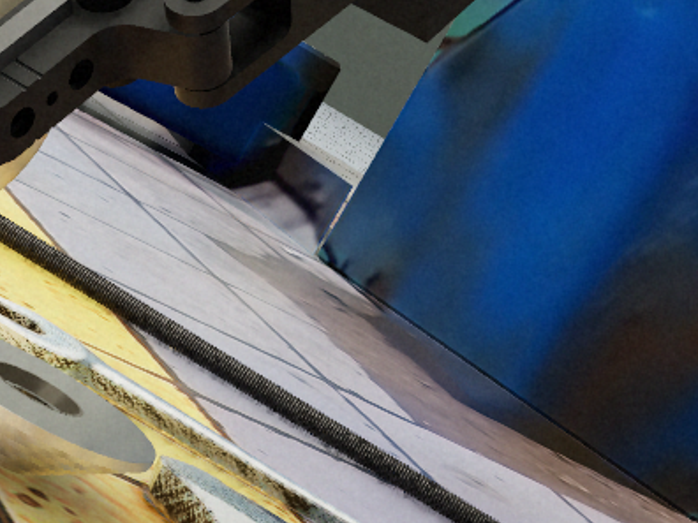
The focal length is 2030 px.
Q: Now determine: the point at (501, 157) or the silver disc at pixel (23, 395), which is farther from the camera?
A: the point at (501, 157)
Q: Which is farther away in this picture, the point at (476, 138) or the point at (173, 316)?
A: the point at (476, 138)
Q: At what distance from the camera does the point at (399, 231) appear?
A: 147 centimetres
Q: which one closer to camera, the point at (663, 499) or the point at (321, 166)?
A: the point at (663, 499)
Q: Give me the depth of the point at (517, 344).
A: 138 centimetres
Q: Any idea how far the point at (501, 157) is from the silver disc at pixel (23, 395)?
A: 93 centimetres
